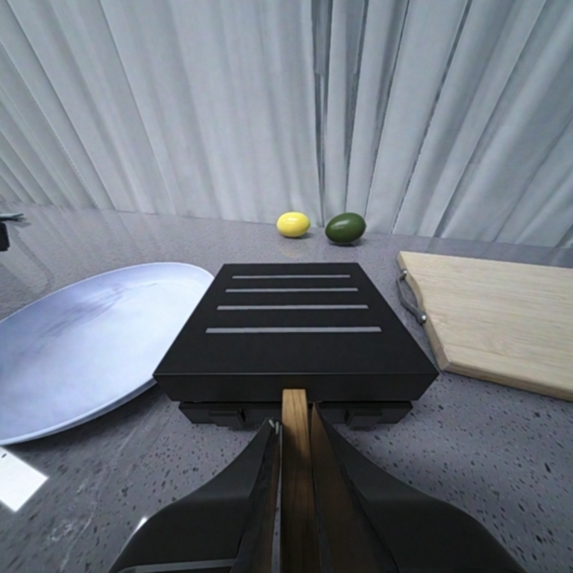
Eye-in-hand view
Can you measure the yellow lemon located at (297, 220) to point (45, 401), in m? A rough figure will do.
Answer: About 0.42 m.
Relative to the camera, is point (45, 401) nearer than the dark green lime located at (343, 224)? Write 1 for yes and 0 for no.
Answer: 1
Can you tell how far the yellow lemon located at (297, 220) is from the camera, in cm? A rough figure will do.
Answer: About 41 cm.
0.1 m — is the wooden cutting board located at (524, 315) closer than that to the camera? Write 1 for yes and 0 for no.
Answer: 0
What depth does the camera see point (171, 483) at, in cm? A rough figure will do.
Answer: About 11 cm.
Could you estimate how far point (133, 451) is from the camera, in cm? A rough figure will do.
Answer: About 13 cm.
